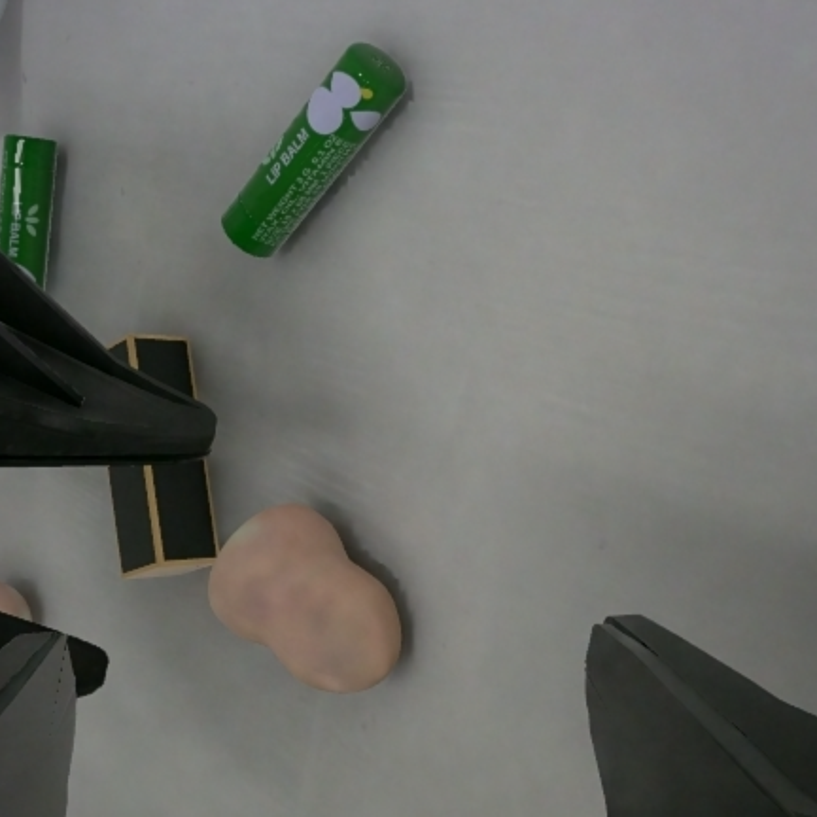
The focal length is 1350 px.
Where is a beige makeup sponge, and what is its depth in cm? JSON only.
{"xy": [312, 613], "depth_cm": 34.4}
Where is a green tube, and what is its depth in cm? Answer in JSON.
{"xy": [256, 235], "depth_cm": 38.6}
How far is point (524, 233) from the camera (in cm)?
33.2
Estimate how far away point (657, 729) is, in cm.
12.1
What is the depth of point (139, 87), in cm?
46.0
